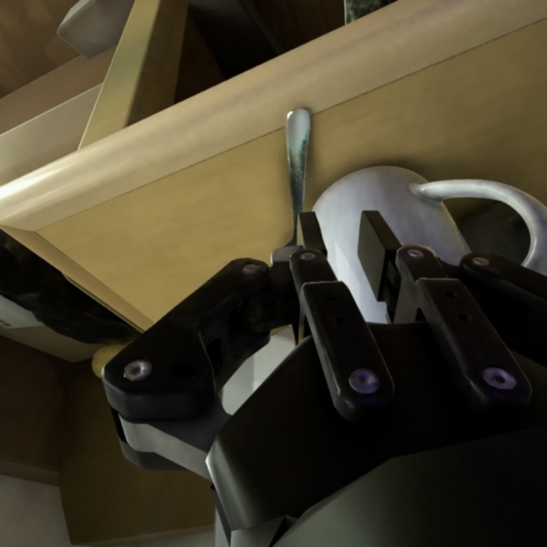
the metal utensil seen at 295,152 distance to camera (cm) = 21.9
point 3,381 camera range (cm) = 89.3
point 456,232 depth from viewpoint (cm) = 20.2
